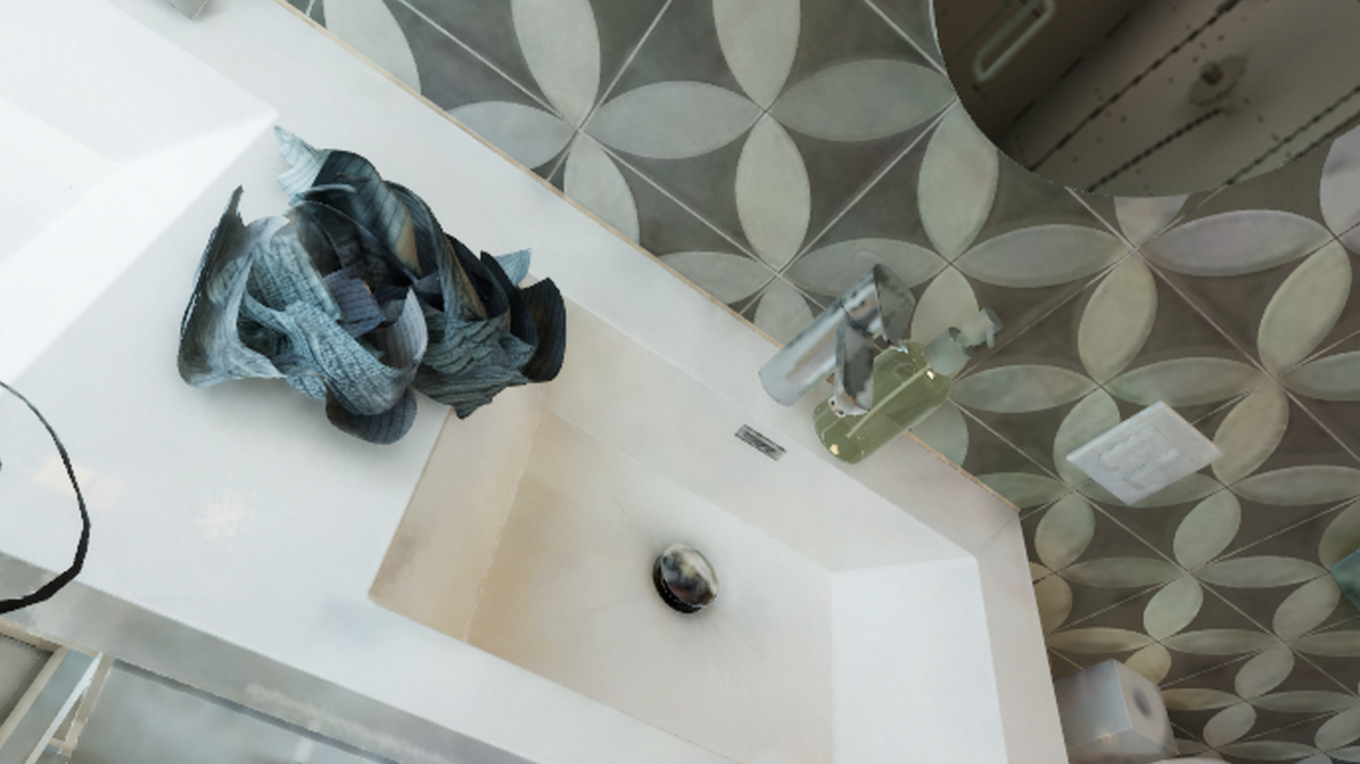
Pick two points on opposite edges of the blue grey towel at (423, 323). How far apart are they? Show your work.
True size ≈ 22.5 cm
Opposite edges: (206, 245), (559, 372)
Size in pixels = √((559 - 206)² + (372 - 245)²) = 375 px
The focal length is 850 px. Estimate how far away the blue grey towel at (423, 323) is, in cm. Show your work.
Distance from the camera = focal length × true size / size in pixels = 850 × 22.5 / 375 = 51.0 cm
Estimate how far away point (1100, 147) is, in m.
0.676
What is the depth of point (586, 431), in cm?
81.6
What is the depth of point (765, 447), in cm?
80.9
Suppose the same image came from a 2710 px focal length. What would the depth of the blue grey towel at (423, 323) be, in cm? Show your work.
Distance from the camera = focal length × true size / size in pixels = 2710 × 22.5 / 375 = 162.6 cm
